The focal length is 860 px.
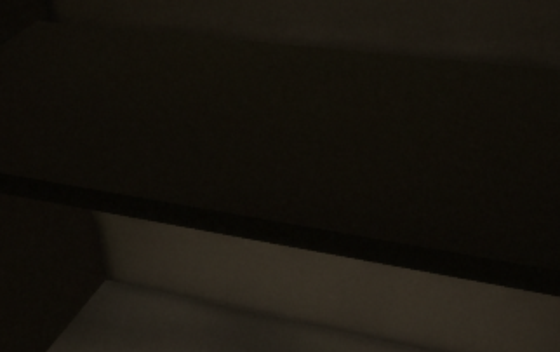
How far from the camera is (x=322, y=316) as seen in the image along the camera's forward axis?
0.941 meters

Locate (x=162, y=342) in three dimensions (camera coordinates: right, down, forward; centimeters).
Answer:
(-12.9, 18.2, 94.1)

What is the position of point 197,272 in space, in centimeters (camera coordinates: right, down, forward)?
(-9.4, 11.0, 97.7)

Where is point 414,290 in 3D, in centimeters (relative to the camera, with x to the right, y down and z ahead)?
(13.5, 11.5, 87.5)

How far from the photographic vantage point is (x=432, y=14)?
2.343ft

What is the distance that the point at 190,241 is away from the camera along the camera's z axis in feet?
3.130

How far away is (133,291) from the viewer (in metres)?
1.016

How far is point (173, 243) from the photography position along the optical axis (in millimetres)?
966

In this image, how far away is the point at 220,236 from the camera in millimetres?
933

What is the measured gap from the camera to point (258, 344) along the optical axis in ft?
3.054

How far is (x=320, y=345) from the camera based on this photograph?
0.923 m

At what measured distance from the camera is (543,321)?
83.8 centimetres
